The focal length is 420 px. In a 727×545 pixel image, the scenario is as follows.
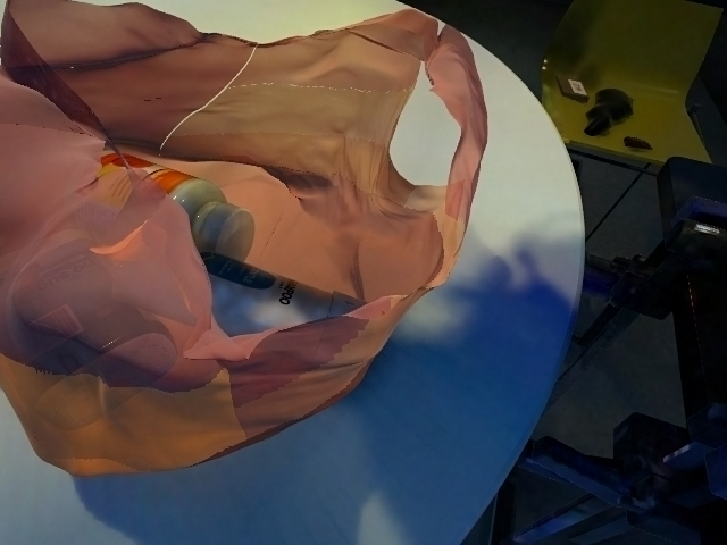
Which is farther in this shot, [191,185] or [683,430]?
[683,430]

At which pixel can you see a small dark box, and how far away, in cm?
(575, 92), 115.7 cm

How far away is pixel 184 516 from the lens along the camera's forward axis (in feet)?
0.59

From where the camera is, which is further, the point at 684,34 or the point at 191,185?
the point at 684,34

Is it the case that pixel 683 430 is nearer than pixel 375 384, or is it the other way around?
pixel 375 384

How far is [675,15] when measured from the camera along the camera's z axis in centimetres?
111.7

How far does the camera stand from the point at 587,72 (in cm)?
122.8

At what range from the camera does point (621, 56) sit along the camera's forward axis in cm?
119.8

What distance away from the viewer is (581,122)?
1095 mm

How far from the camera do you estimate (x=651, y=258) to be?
17.05 inches

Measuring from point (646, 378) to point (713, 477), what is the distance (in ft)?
4.63

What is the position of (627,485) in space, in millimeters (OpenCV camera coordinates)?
(195, 158, 312)

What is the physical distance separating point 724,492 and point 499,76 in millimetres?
407

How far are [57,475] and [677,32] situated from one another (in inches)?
61.04

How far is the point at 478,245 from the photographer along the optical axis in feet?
0.95

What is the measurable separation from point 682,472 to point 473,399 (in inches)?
8.21

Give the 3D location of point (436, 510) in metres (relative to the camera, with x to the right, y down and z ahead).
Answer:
(0.032, 0.104, 0.185)

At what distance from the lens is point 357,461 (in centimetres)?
19.6
